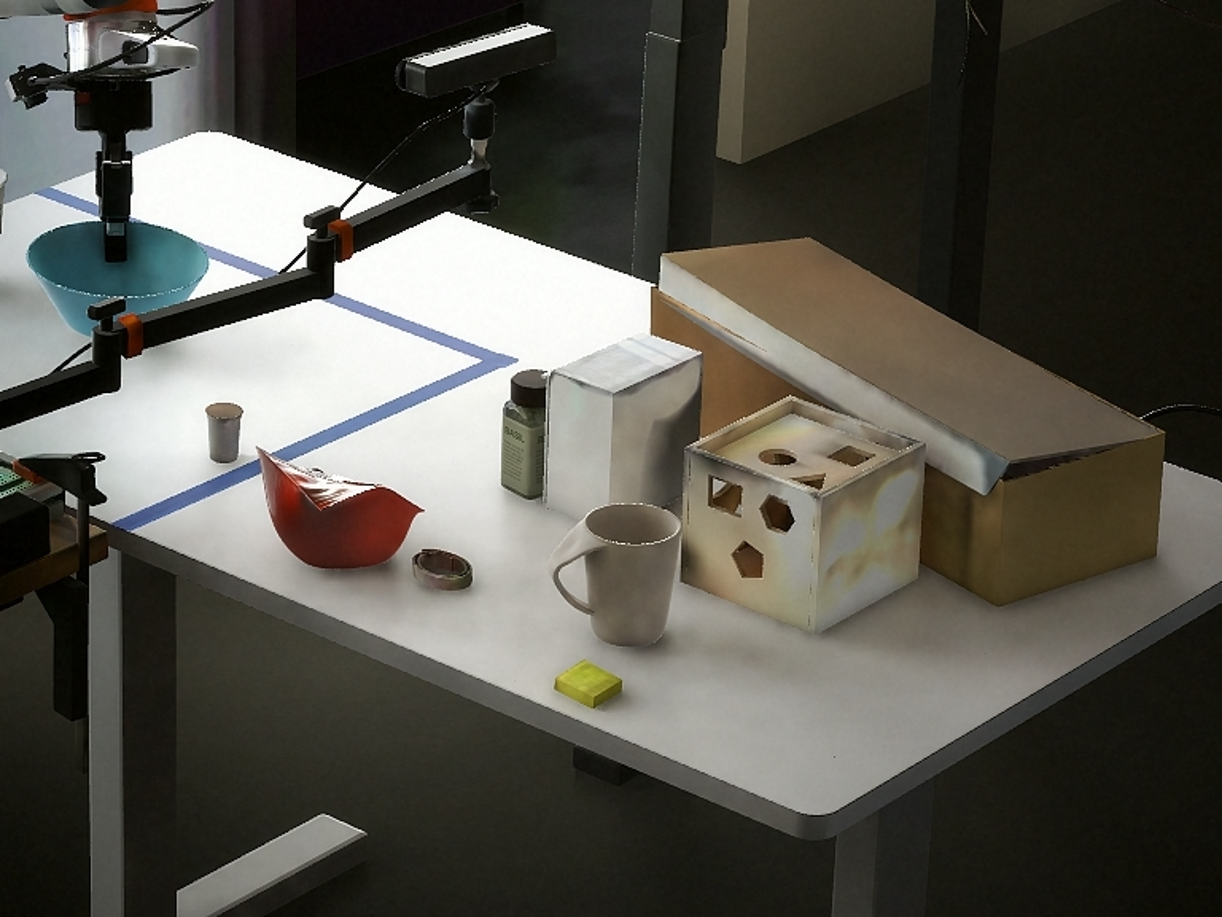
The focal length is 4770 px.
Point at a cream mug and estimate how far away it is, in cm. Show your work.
Pixel: (613, 534)
Opposite edges: (599, 639), (622, 503)
Size in the image = √((622 − 599)² + (639 − 503)²) = 138 px
Real size ≈ 11.7 cm
Distance from the camera = focal length × real size / size in the image = 4770 × 11.7 / 138 = 404.4 cm
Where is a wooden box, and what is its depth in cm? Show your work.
Pixel: (764, 559)
Opposite edges: (682, 507), (921, 522)
Size in the image = √((921 − 682)² + (522 − 507)²) = 239 px
Real size ≈ 20.8 cm
Distance from the camera = focal length × real size / size in the image = 4770 × 20.8 / 239 = 415.1 cm
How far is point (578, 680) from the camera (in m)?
3.931
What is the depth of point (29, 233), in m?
4.790
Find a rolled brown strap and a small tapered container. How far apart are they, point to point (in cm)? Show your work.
Rolled brown strap: at (430, 578), depth ≈ 409.6 cm
Small tapered container: at (223, 414), depth ≈ 429.7 cm
Difference in the image plane ≈ 24.1 cm
Depth difference = 429.7 − 409.6 = 20.1 cm
Distance = √(difference in the image plane² + depth difference²) = √(24.1² + 20.1²) = 31.4 cm
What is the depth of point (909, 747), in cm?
387.0
